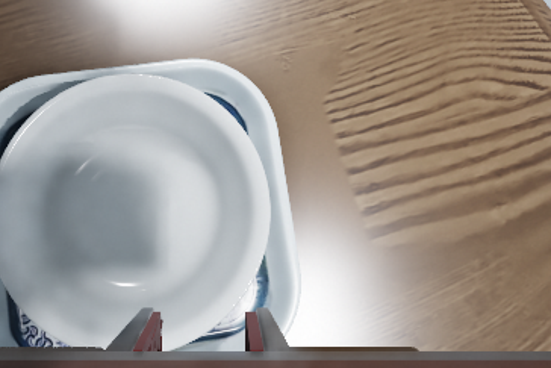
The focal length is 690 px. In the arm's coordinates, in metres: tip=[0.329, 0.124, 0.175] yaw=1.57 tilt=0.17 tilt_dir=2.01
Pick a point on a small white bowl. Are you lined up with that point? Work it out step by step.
Small white bowl: pixel (183, 206)
Spot straight below the gripper: (171, 297)
Gap right in the picture: about 0.006 m
Gap up in the picture: about 0.042 m
Picture right, in the arm's axes = (cos(yaw), sin(yaw)) = (cos(1.57), sin(1.57)) = (0.001, 1.000)
Picture up, in the arm's axes = (-sin(yaw), cos(yaw)) = (-1.000, 0.001)
Move = gap right * picture right + gap up * picture up = 0.006 * (0.001, 1.000) + 0.042 * (-1.000, 0.001) = (-0.042, 0.006) m
Goal = tip + move = (0.329, 0.124) + (-0.042, 0.006) = (0.287, 0.130) m
Length of the move = sqrt((-0.042)^2 + 0.006^2) = 0.042 m
Lined up (within 0.02 m)? 0.042 >= 0.02, so no
